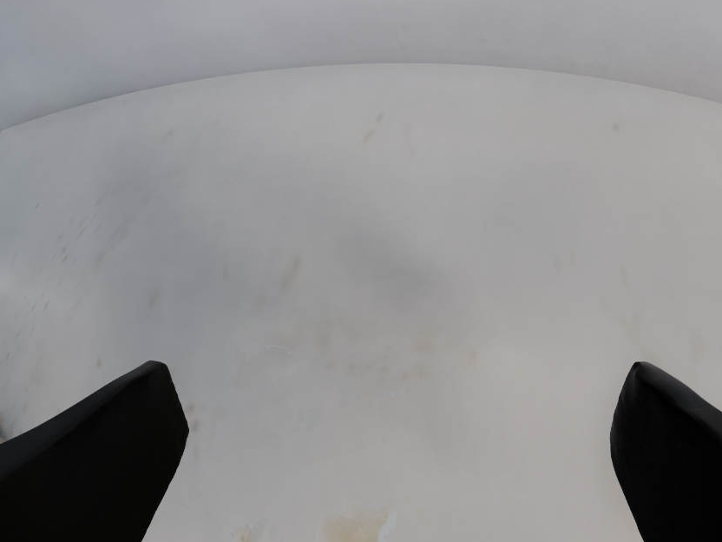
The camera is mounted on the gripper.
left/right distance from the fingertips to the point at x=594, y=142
Right 8.4 cm.
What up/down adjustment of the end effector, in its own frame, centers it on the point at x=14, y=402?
Down 8.1 cm.
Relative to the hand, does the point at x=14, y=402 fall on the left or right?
Left.
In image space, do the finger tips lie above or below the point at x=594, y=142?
Below.
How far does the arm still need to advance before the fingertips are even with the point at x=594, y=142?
12.2 cm.
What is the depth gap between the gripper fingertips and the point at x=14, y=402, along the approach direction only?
7.7 cm.
